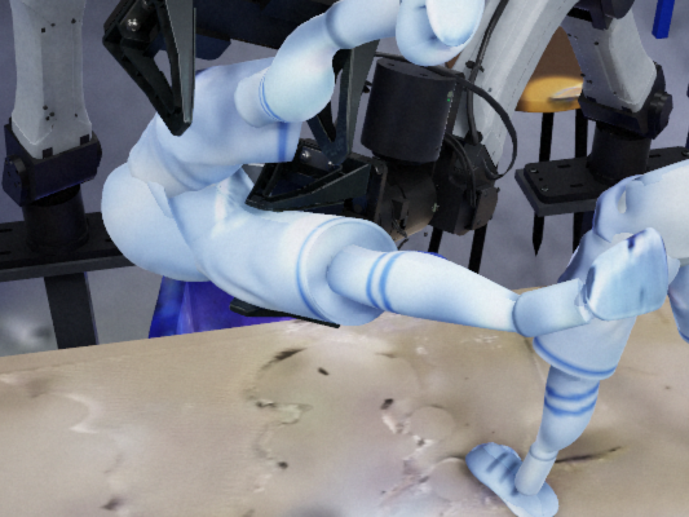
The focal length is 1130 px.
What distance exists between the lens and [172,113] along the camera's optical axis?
0.570m

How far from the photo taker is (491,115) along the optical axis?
2.789 ft

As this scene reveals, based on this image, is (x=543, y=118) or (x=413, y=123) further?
(x=543, y=118)

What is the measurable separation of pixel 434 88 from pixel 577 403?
0.258m

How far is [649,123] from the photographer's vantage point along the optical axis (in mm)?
1187

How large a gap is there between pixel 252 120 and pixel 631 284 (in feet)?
0.683

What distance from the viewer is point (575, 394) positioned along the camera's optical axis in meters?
0.829

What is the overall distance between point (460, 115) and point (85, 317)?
54.9 centimetres

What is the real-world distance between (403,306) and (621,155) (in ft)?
2.319

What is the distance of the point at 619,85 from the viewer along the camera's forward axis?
110.7 centimetres

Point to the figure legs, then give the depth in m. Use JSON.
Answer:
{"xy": [334, 257], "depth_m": 0.623}

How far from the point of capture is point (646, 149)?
4.054 ft

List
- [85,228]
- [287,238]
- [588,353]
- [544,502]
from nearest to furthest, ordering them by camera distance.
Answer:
[287,238] → [588,353] → [544,502] → [85,228]

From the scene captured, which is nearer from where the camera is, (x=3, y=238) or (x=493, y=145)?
(x=493, y=145)

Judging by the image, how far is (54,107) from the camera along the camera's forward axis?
1.014m

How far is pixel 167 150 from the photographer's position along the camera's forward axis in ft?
2.023

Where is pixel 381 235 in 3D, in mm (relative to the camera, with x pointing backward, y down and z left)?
(-644, -13, -21)

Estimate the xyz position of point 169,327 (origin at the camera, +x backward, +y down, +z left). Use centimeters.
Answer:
(-135.8, 8.4, 21.1)
